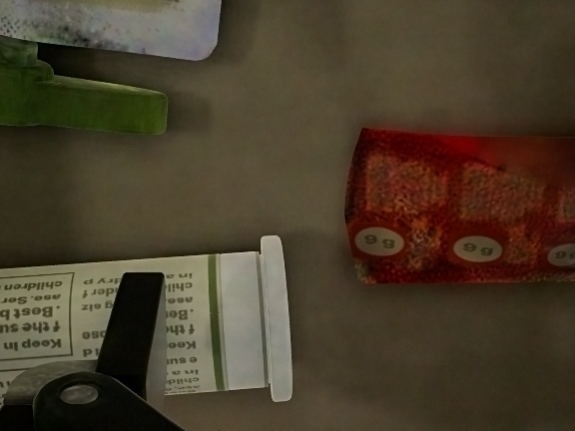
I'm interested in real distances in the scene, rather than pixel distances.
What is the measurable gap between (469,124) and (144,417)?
0.127 m

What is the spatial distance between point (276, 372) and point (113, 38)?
0.249 ft

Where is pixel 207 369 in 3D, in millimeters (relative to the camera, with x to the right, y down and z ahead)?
(-17, 32, 185)

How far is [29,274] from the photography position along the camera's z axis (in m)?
0.189

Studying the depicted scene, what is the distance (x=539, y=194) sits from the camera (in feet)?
0.683

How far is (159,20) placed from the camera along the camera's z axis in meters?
0.180

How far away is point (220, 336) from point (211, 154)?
0.045 m

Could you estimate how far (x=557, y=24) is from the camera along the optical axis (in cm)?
20.2

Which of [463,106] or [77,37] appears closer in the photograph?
[77,37]

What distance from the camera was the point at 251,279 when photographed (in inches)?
7.32

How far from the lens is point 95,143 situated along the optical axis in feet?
0.655

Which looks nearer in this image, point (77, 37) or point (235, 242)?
point (77, 37)

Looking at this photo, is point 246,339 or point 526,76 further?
point 526,76

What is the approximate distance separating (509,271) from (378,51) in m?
0.062

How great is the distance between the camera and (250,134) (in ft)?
0.666

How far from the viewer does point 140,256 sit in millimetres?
209

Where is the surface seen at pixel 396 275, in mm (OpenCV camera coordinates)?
(26, 14, 212)
